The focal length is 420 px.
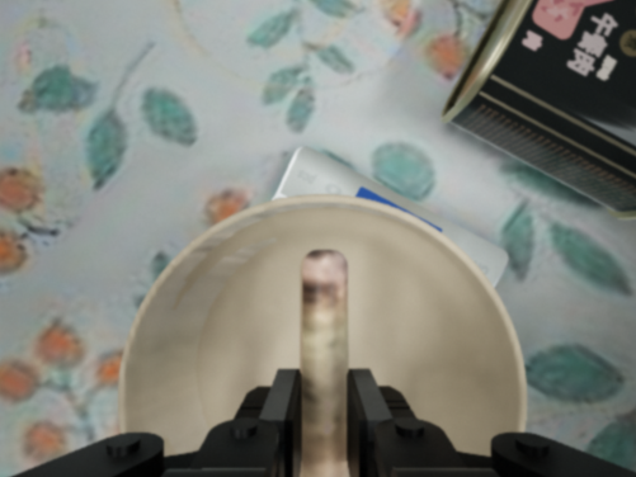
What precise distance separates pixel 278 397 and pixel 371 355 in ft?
0.275

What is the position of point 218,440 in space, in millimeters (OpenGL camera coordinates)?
(-16, -33, -68)

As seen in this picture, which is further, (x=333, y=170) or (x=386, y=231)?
(x=333, y=170)

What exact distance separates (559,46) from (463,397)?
122 millimetres

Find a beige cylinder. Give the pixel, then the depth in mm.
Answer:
[326, 360], 104 mm

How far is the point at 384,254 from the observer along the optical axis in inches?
5.91

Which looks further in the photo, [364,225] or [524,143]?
[524,143]

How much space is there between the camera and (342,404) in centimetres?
10.5

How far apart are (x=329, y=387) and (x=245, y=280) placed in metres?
0.064

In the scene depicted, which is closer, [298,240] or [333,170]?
[298,240]

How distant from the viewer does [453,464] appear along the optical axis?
0.061 metres

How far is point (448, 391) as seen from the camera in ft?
0.494

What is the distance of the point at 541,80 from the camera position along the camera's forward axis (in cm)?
13.8

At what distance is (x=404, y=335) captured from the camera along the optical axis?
0.163 metres

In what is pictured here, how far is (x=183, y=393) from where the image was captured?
0.146 m

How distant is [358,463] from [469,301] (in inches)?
2.83

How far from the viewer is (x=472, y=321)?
13.6 centimetres

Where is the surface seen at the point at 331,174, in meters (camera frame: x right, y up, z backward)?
(0.006, 0.028, -0.180)
